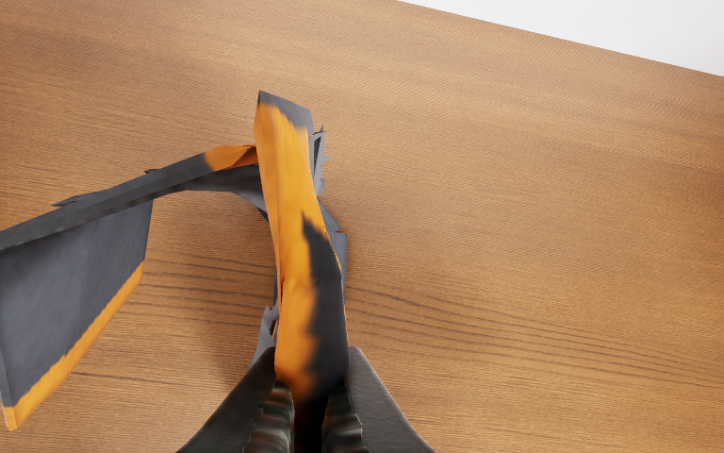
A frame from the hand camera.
Input: The spot at pixel (435,282) from the spot at pixel (335,261), distance (mm)? Tell me briefly.
Output: ~444 millimeters
Input: The spot at pixel (342,394) from the spot at pixel (4,381), distance (mm)? Tell me briefly.
Output: ~142 millimeters
Input: The spot at pixel (567,316) from the spot at pixel (646,273), distance (mm)? Tell me briefly.
Output: ~123 millimeters
Input: Which is the closer of the two, the spot at pixel (342,394) or the spot at pixel (567,316)? Tell me briefly.
Output: the spot at pixel (342,394)
Input: the spot at pixel (86,393) or the spot at pixel (435,282) nearer to camera
Tell me briefly.
Output: the spot at pixel (86,393)
Input: From where the camera sits, does the spot at pixel (335,261) lie nearer than the spot at pixel (4,381)? (Y/N)
Output: Y
